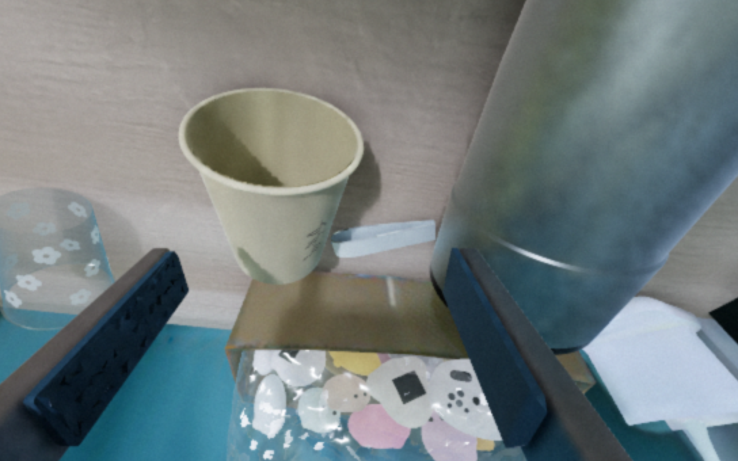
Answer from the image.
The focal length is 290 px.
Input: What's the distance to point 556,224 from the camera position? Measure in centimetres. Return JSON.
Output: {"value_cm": 10.3}
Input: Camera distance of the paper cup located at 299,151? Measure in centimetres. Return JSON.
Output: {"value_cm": 16.2}
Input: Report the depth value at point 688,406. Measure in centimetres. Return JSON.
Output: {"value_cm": 24.1}
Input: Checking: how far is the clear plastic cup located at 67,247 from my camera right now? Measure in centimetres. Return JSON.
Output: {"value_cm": 16.0}
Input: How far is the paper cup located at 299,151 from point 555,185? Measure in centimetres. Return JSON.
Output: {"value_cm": 12.2}
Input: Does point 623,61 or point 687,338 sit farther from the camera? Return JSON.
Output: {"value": "point 687,338"}
